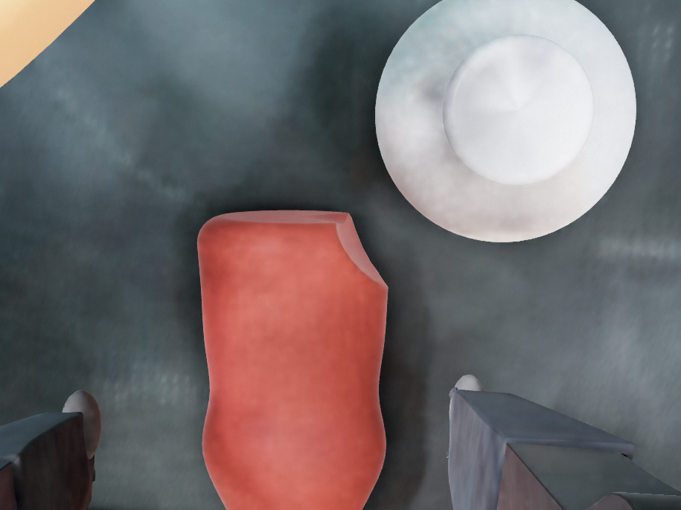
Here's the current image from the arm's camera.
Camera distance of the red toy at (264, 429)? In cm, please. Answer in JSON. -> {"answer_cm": 15.4}
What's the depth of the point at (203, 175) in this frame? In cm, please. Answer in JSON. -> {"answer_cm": 17.7}
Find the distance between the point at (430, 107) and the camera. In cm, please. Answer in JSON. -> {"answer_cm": 12.6}
